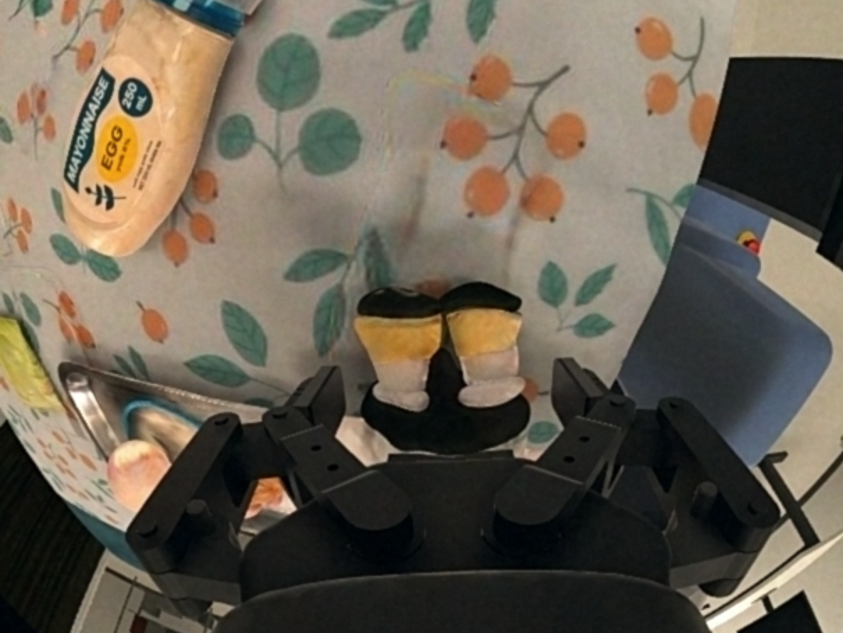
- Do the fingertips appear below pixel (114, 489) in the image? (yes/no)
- no
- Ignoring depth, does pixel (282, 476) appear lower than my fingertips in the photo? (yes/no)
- yes
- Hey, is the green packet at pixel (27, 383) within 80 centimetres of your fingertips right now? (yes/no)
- yes
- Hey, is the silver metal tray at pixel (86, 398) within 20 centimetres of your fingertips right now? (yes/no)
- no
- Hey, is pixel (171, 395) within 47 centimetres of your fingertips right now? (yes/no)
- yes
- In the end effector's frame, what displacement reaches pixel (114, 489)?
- 26.3 centimetres to the left, 12.3 centimetres down, 1.5 centimetres forward
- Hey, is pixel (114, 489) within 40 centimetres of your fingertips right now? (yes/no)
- yes
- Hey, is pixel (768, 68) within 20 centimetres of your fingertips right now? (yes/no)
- no
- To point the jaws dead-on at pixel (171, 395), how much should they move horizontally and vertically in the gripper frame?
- 17.8 centimetres to the left, 3.9 centimetres down
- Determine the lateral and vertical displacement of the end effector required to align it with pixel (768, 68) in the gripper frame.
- 29.0 centimetres to the right, 22.1 centimetres up
